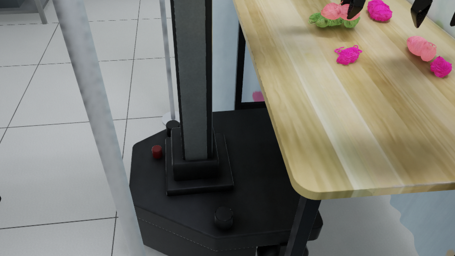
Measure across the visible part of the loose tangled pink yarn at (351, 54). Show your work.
Actual span ≈ 6.0 cm
Edges: (338, 57), (361, 52)
Span in the image = √((361 - 338)² + (57 - 52)²) = 24 px
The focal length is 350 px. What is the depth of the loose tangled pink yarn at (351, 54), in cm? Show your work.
Distance = focal length × actual span / span in the image = 350 × 6.0 / 24 = 87.5 cm
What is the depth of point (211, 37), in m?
0.836
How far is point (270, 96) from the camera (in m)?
0.788
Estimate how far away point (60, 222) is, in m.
1.370
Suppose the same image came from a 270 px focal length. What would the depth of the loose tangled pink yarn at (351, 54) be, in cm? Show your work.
Distance = focal length × actual span / span in the image = 270 × 6.0 / 24 = 67.5 cm
